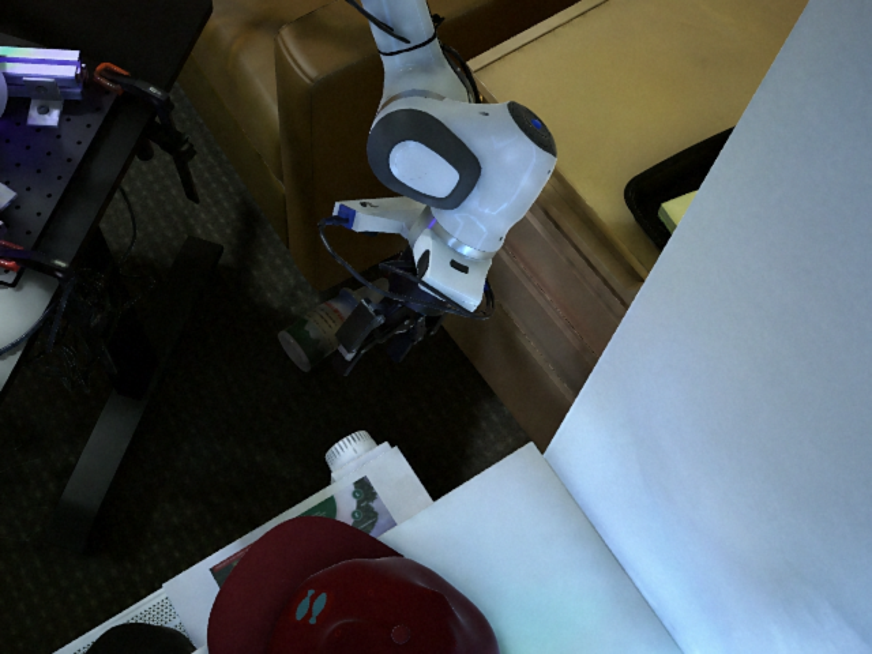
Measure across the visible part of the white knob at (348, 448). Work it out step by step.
Physical size ≈ 6.0 cm
Edge pixels: (327, 461), (370, 436)
Size in pixels = √((370 - 327)² + (461 - 436)²) = 50 px
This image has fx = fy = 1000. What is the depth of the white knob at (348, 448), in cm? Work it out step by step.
Distance from the camera = focal length · physical size / size in pixels = 1000 · 6.0 / 50 = 120.0 cm
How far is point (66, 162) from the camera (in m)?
1.15
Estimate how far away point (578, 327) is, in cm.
136.1
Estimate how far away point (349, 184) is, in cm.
157.7
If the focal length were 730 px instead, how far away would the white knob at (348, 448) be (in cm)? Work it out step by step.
Distance from the camera = focal length · physical size / size in pixels = 730 · 6.0 / 50 = 87.6 cm
